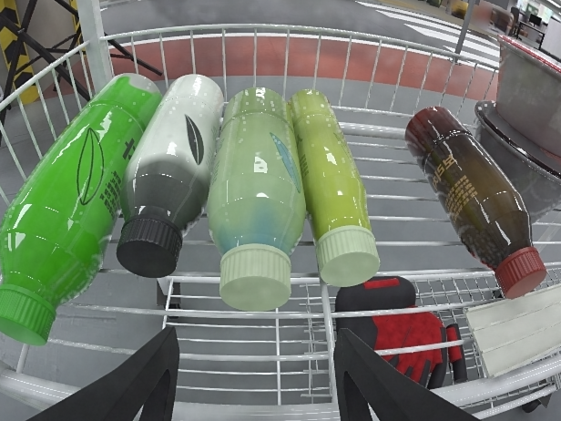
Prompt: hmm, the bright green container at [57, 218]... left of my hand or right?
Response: left

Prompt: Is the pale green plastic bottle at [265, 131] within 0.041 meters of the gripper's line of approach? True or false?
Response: false

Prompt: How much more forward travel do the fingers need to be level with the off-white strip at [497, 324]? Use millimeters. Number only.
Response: 26

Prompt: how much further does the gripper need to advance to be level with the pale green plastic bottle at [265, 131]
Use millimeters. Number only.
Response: 106

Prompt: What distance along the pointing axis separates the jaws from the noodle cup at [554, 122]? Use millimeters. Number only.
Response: 90

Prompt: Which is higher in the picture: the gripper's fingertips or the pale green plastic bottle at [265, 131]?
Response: the pale green plastic bottle at [265, 131]

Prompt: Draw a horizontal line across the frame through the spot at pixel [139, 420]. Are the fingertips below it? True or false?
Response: false

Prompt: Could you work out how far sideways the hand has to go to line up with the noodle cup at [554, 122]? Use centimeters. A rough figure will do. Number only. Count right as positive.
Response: 21

